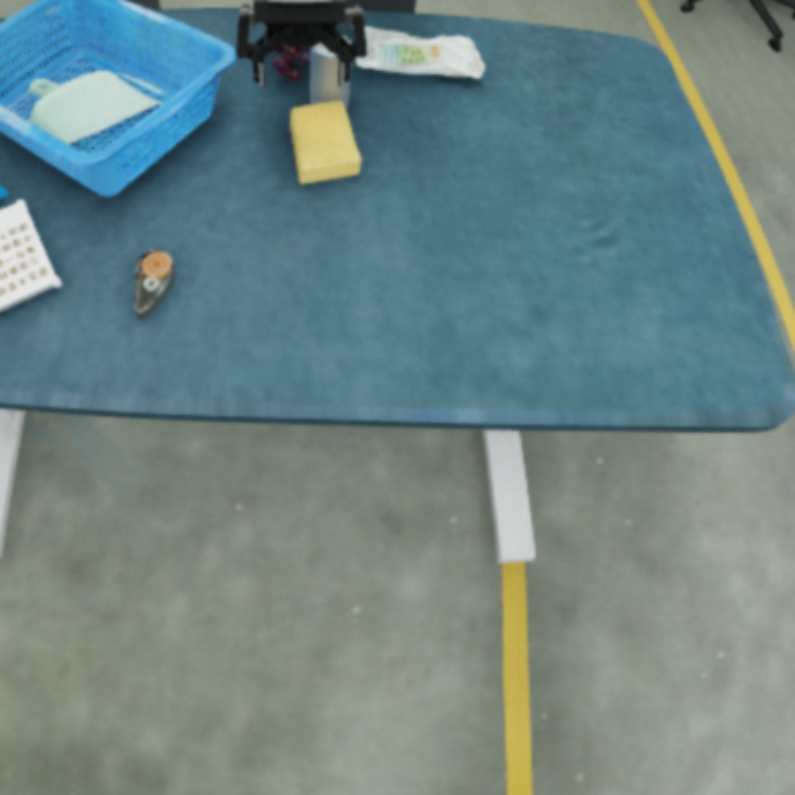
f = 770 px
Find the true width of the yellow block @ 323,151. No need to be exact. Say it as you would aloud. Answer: three inches
